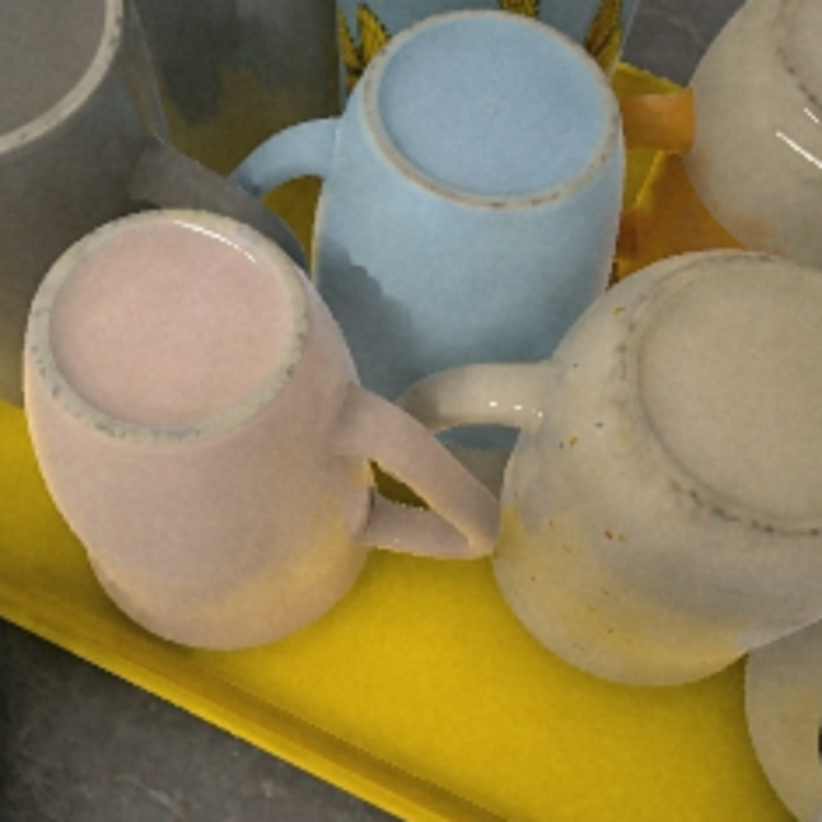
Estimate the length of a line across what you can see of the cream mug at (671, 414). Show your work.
Actual size ≈ 8.3 cm
Edge pixels: (609, 290), (782, 636)
Apparent size = sqrt((782 - 609)^2 + (636 - 290)^2) = 387 px
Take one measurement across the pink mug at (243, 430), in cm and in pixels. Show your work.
Actual size ≈ 7.7 cm
Edge pixels: (91, 560), (345, 344)
Apparent size = sqrt((345 - 91)^2 + (560 - 344)^2) = 333 px
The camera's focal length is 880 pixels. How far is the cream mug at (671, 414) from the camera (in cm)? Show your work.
Depth = focal length * actual size / apparent size = 880 * 8.3 / 387 = 18.9 cm
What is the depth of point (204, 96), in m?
0.270
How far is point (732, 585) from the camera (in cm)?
17.6
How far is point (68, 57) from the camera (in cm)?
17.7
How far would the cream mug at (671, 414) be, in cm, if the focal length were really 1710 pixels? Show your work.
Depth = focal length * actual size / apparent size = 1710 * 8.3 / 387 = 36.7 cm
